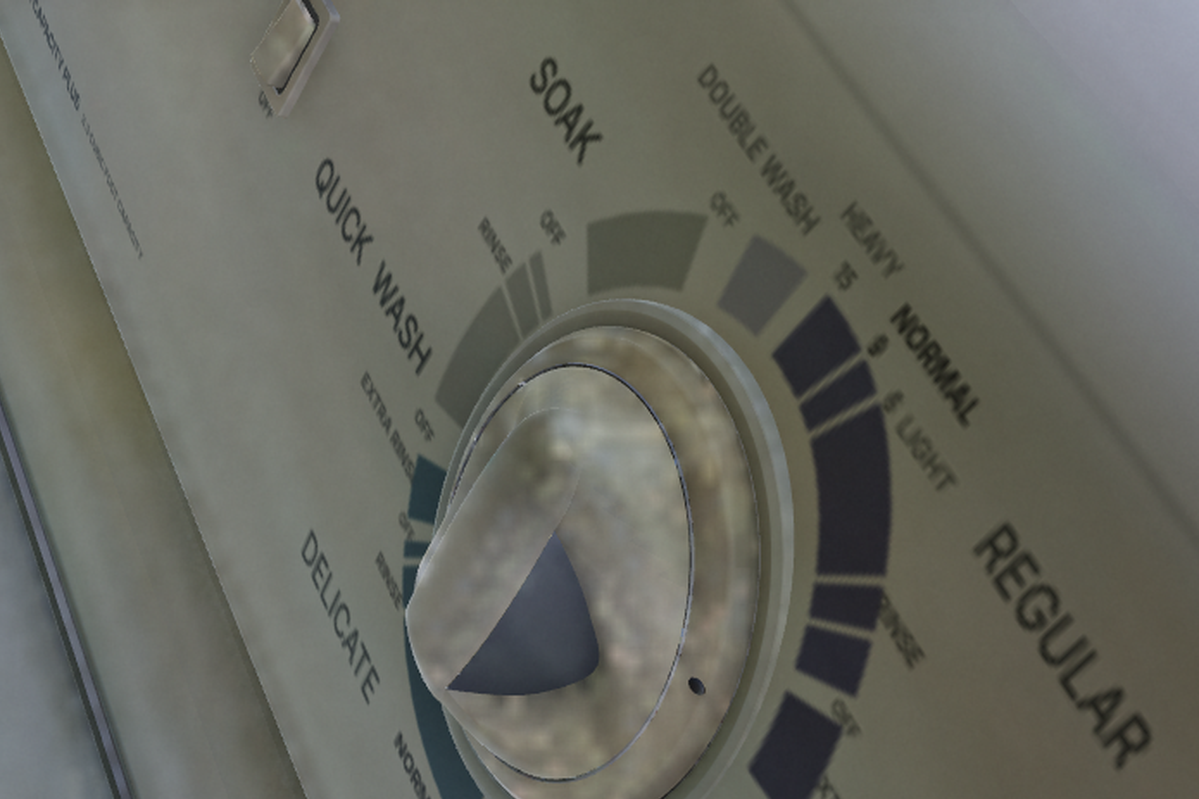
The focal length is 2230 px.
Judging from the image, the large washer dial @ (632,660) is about 0.063 m long.
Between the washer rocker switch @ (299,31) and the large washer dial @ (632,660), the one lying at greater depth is the washer rocker switch.
